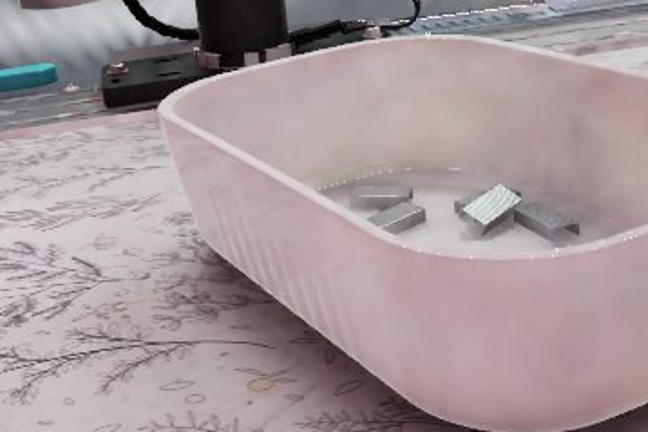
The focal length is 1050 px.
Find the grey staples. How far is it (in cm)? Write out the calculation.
Position in the image: (381, 194)
Edge pixels: (349, 197), (412, 197)
Size in pixels = 412 − 349 = 63 px
Actual size ≈ 3.0 cm
Distance from the camera = focal length × actual size / size in pixels = 1050 × 3.0 / 63 = 50.0 cm
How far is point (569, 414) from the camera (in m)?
0.290
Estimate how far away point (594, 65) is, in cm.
42.1
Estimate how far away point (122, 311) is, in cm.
41.4
